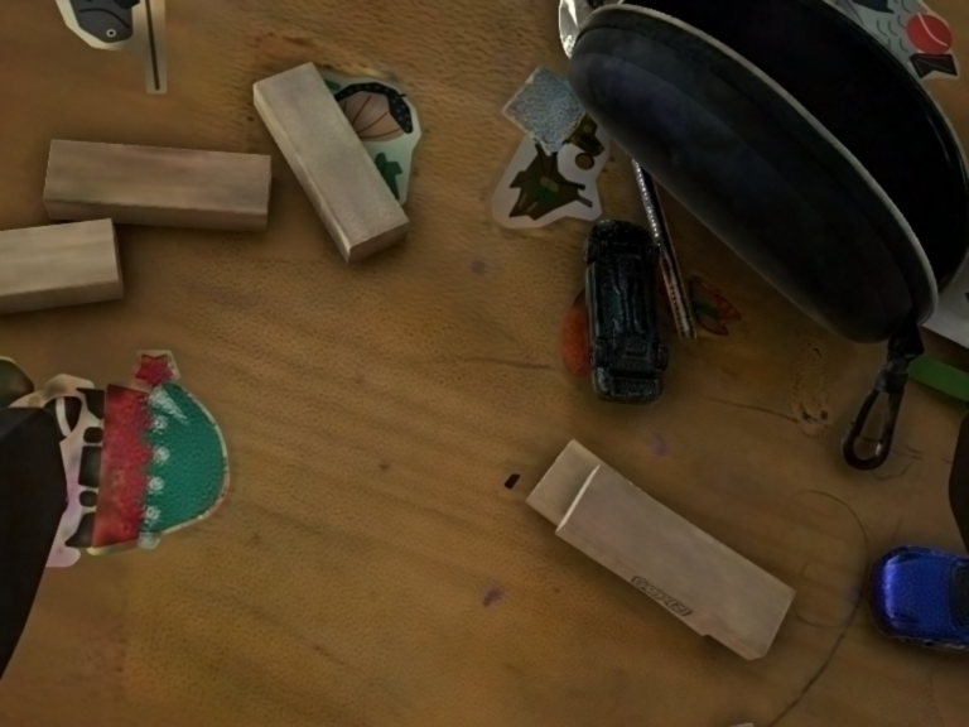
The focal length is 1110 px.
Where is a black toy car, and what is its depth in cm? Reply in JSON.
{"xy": [615, 309], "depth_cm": 39.5}
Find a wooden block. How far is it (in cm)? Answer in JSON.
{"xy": [292, 112], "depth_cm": 40.8}
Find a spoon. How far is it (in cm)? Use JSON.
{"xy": [679, 297], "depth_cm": 41.6}
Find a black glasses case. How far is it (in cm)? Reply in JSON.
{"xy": [843, 120], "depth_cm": 43.5}
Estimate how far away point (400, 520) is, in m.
0.374
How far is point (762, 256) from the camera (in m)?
0.383
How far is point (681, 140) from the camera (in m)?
0.371
